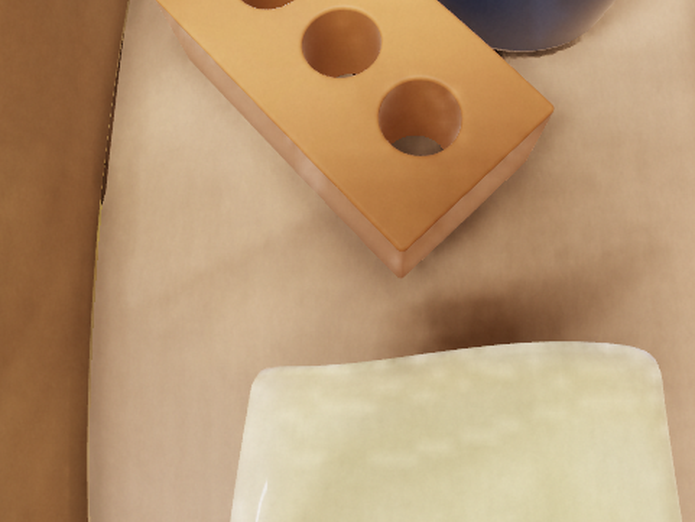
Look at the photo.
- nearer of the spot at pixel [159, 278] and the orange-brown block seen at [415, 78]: orange-brown block seen at [415, 78]
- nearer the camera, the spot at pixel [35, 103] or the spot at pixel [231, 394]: spot at pixel [35, 103]
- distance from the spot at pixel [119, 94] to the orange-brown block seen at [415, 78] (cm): 10.4
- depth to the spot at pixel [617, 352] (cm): 11.1
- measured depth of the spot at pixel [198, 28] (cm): 16.9
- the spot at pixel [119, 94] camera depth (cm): 21.1
